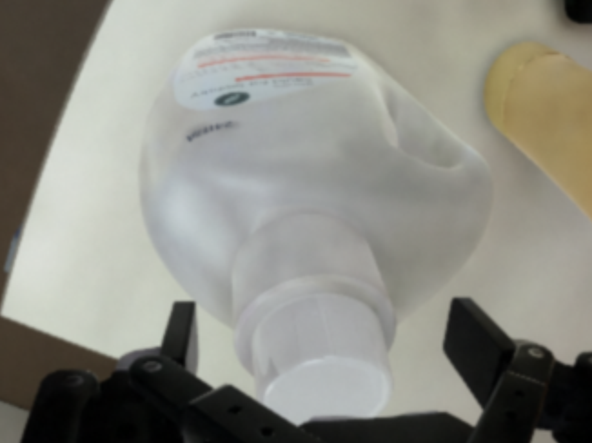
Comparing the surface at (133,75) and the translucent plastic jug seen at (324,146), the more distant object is the surface at (133,75).
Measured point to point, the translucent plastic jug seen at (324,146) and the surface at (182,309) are 97 millimetres apart.
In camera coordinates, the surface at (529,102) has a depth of 338 millimetres.
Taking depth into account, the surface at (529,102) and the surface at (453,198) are 184 millimetres apart.
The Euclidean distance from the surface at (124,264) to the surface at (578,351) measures 630 millimetres.
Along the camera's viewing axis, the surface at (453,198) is 211 millimetres out.
